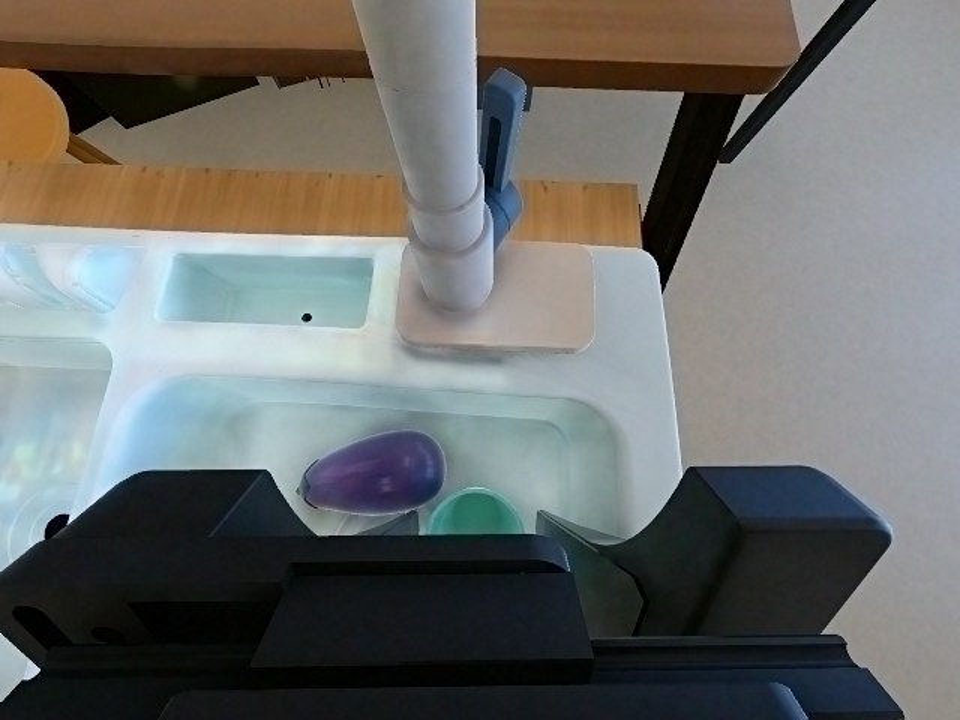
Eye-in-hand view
alignment offset from the tool axis to the spot at column 563, row 251: Right by 4 centimetres and up by 10 centimetres.
lateral and vertical fingertip move to the purple eggplant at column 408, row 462: Left by 3 centimetres and up by 2 centimetres.
hand-cam up/down offset from the tool axis to the spot at column 507, row 224: Up by 12 centimetres.
camera-to-purple eggplant distance: 16 centimetres.
